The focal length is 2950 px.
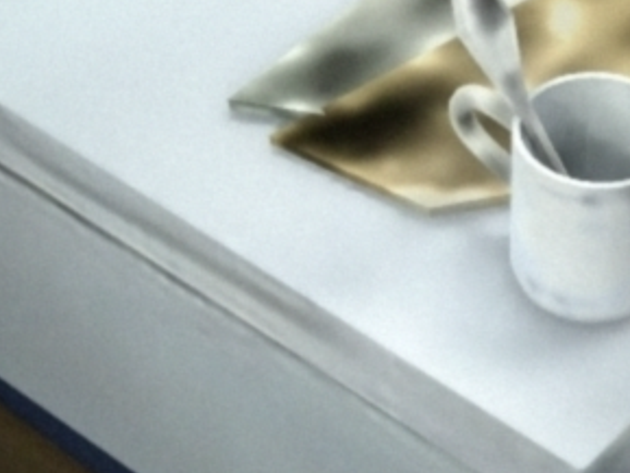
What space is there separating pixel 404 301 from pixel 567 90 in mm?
112

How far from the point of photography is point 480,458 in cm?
121.8

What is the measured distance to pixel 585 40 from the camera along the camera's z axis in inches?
51.33

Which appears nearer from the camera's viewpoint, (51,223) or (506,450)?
(506,450)

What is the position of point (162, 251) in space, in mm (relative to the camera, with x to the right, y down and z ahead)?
(-68, 7, 1317)

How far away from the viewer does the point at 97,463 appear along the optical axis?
5.120 feet

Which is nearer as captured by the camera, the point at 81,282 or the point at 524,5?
the point at 524,5

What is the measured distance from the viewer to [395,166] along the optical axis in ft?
4.19

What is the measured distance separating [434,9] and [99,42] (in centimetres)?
15.6

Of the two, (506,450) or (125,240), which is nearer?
(506,450)

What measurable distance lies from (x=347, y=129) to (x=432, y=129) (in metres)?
0.04

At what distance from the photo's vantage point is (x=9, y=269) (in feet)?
4.80

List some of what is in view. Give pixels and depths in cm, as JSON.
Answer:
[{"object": "grey spoon", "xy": [500, 64], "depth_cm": 117.8}, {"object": "white mug", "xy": [613, 151], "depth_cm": 122.8}]

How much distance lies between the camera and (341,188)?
4.202 ft

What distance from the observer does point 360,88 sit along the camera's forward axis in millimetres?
1308

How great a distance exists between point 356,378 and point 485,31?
0.17 meters

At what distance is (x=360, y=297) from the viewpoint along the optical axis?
1.24 metres

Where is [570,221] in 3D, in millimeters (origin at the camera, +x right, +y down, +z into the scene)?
(101, -6, 1172)
